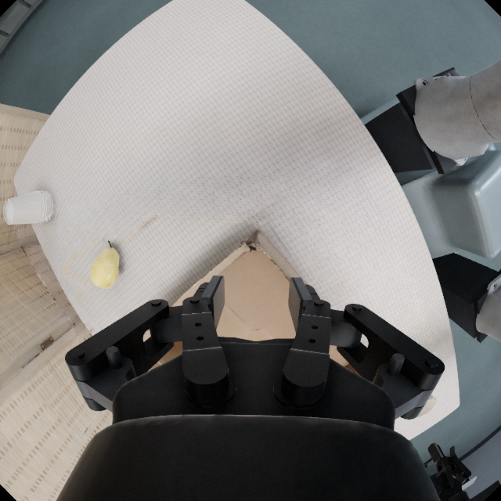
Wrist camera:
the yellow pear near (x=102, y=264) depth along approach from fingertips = 20 centimetres
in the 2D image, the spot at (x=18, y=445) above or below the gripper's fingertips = below
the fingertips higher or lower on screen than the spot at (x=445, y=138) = lower
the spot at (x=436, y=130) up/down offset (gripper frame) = up 19 centimetres
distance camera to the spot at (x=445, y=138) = 27 centimetres
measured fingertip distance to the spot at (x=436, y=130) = 40 centimetres
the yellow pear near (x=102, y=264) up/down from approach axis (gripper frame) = down 5 centimetres
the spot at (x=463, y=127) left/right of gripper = right
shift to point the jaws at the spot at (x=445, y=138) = right 32 centimetres, then up 18 centimetres
